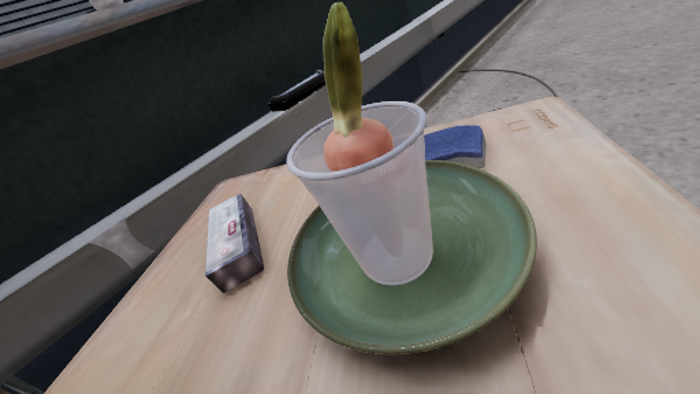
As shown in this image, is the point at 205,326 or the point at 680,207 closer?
the point at 680,207

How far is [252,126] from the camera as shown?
34.30 inches

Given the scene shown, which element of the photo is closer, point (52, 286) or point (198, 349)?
point (198, 349)

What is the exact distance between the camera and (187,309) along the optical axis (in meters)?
0.31

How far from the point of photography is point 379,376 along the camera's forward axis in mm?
195

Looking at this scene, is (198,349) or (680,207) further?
(198,349)

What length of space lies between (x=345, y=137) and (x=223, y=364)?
0.22 meters

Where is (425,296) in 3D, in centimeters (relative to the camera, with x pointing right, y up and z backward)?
(5.8, -7.6, -21.9)

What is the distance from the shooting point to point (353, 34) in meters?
0.14

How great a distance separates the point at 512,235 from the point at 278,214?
0.955ft

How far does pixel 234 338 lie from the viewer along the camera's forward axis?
10.29 inches

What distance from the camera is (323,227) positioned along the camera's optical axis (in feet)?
0.99

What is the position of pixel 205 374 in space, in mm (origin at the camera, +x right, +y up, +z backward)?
(-123, -151, -243)

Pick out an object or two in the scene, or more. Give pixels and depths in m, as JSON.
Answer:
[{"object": "translucent plastic cup", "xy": [387, 237], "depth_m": 0.193}, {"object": "orange carrot", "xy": [358, 134], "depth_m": 0.157}]

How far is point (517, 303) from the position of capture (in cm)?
20.1

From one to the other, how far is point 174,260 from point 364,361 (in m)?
0.32

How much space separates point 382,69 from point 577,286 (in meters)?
1.12

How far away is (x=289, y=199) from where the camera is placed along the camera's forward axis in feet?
1.39
